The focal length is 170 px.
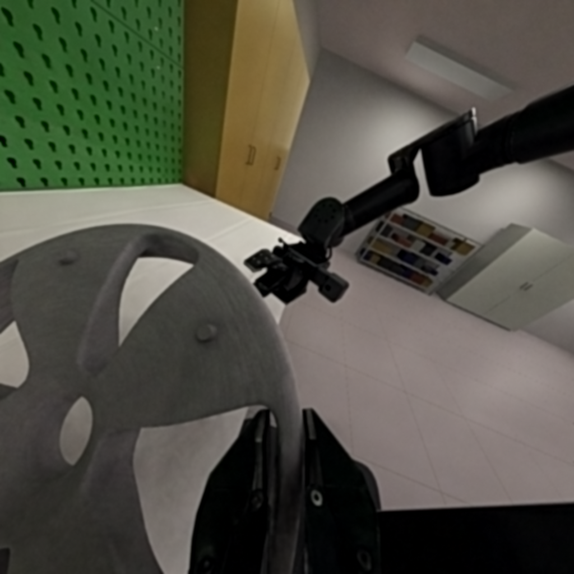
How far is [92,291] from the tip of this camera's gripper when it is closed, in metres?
0.153

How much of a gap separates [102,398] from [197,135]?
145.4 centimetres

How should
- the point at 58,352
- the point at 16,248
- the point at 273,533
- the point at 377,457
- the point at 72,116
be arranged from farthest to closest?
the point at 377,457 → the point at 72,116 → the point at 16,248 → the point at 58,352 → the point at 273,533

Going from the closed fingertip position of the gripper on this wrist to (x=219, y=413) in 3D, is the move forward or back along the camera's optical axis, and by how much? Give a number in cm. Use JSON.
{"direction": "back", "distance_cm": 1.9}

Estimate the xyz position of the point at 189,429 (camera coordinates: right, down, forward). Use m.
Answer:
(-0.147, 0.214, 0.258)

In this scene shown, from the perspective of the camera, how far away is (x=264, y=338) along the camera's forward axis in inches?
3.81

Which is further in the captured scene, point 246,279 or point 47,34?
point 47,34

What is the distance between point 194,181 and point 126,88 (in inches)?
22.04

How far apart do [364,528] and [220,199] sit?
1536 mm

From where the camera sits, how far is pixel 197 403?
85 millimetres

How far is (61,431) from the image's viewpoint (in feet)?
0.711

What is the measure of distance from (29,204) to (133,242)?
29.49 inches

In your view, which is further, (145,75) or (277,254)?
(145,75)

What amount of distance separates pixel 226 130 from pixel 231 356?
141.5cm

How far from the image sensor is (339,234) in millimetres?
422

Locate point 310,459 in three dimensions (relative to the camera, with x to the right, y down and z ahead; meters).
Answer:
(0.011, 0.082, 0.082)

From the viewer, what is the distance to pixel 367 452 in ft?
3.546

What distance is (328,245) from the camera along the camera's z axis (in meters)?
0.462

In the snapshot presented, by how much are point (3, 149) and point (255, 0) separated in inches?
49.93

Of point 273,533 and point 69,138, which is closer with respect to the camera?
point 273,533

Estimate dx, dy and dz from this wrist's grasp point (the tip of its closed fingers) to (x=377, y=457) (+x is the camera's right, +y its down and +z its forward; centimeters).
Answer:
(56.7, 98.3, 97.8)

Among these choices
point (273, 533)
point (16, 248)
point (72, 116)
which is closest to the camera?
point (273, 533)

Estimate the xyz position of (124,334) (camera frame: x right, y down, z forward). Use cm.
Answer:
(-30.7, 8.9, 32.5)

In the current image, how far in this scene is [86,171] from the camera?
638mm

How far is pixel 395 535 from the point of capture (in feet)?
1.167

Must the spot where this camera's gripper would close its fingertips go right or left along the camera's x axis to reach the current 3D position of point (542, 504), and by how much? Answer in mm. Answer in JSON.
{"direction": "right", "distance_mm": 334}

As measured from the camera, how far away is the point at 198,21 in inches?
32.28
